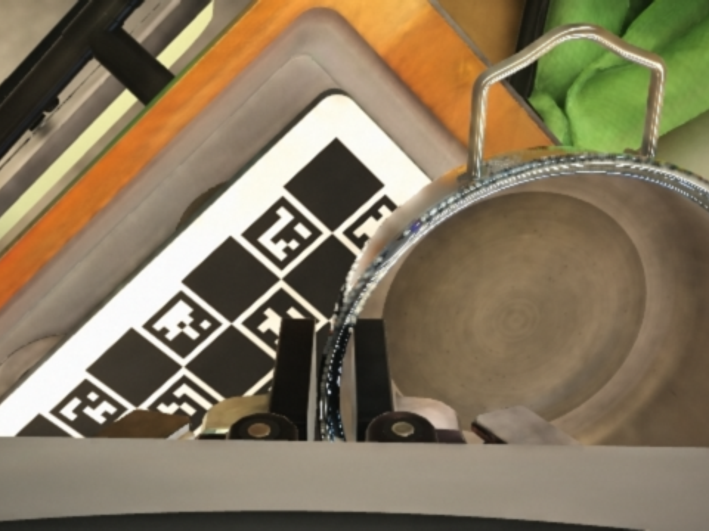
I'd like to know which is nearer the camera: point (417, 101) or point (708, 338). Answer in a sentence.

In the comparison between point (417, 101) and point (708, 338), the closer to the camera is point (708, 338).

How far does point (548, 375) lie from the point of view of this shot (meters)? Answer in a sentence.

From the viewpoint of this photo, point (548, 375) is 0.230 meters away.

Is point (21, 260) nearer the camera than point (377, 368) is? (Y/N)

N.

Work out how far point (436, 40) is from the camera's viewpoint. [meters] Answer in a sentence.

Point (436, 40) has a depth from the camera of 0.296 meters.

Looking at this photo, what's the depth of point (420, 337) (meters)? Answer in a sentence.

The estimated depth of point (420, 337) from the camera is 0.219 meters.

